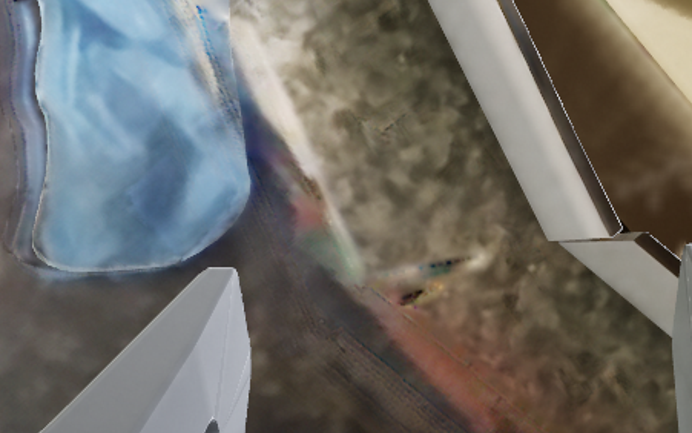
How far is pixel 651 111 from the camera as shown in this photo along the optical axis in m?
0.293

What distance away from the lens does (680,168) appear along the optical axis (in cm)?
31.5

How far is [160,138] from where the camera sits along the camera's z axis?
1.763ft

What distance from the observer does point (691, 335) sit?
11.3cm

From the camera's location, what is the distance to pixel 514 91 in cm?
31.9

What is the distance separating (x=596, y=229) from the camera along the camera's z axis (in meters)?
0.276

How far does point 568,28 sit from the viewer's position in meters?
0.314

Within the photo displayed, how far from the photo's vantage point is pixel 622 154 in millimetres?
395
